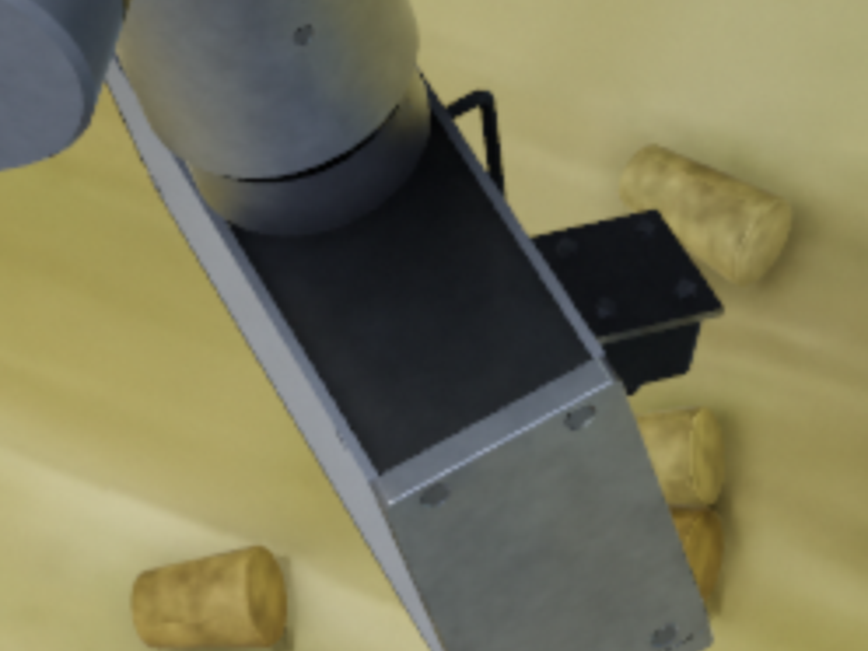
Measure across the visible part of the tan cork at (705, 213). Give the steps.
Real span ≈ 4.0 cm
Edge pixels: (623, 172), (779, 250)
Span in the image = sqrt((779 - 623)^2 + (250 - 172)^2) = 174 px
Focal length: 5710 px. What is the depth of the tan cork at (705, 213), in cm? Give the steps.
Depth = focal length * real span / span in the image = 5710 * 4.0 / 174 = 131.3 cm
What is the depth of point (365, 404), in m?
0.930
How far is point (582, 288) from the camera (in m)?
1.024
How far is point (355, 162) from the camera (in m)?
0.943
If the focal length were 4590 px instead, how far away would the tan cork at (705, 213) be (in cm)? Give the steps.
Depth = focal length * real span / span in the image = 4590 * 4.0 / 174 = 105.5 cm
